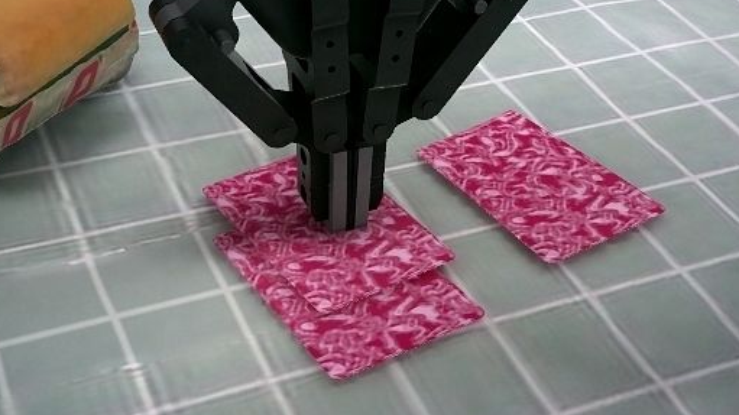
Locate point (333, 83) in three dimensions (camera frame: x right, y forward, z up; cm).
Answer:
(-1.2, 39.9, 4.0)

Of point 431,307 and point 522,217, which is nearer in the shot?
point 431,307

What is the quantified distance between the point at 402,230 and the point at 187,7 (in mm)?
120

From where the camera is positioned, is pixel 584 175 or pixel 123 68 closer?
pixel 584 175

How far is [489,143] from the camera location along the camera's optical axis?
50.2 cm

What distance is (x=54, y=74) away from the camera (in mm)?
448

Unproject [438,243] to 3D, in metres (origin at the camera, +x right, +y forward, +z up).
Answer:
(0.025, 0.445, -0.013)

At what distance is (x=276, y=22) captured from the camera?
0.386 m

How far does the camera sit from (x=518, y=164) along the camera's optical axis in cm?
49.1

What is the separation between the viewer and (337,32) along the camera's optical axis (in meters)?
0.389

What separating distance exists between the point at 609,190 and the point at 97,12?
0.667 feet

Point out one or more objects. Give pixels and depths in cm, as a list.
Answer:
- playing card [391,229]: 45.1 cm

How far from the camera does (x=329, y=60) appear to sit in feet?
1.292

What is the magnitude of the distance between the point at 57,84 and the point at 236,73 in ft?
0.458

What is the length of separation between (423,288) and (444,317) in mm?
16

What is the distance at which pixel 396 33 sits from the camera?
40.1 centimetres

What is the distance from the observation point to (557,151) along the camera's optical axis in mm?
499
